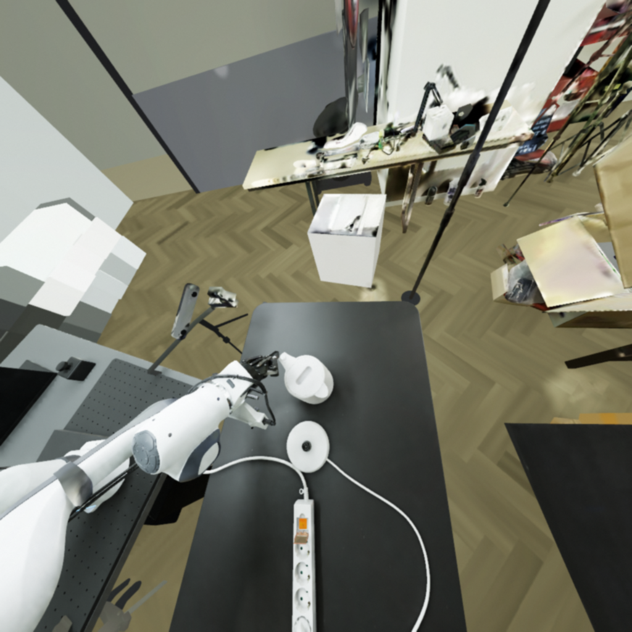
(1) Depth reading at the white power strip at column 302, row 518, in mm? Write numbers in words.
Solution: five hundred twenty-one millimetres
(2) Do you think the surface at column 400, row 355 or the white electric kettle at column 315, row 384 is closer to the camera?
Solution: the white electric kettle at column 315, row 384
(3) Tell me the distance from the viewpoint to the kettle power cable at column 345, row 474. Report lengths in mm. Write numbers in words.
Solution: five hundred sixty-eight millimetres
(4) Let me know the depth of the surface at column 398, row 579. Report lengths in mm. Write numbers in words.
Solution: four hundred sixty-seven millimetres
(5) Does the surface at column 431, row 431 appear closer to the camera than the surface at column 386, row 337 in this picture? Reply YES or NO.
Solution: YES
(6) camera to the surface at column 212, row 488 longer than camera to the surface at column 350, row 582? Reply YES or NO.
Solution: YES
(7) What is the direct line distance between the white power strip at column 302, row 518 and the kettle power cable at column 345, row 474, in mm? Write numbers in words.
Solution: one hundred fifty-one millimetres
(8) Let me know whether the surface at column 290, row 498 is farther from the camera than 900 millimetres. Reply YES or NO.
Solution: NO
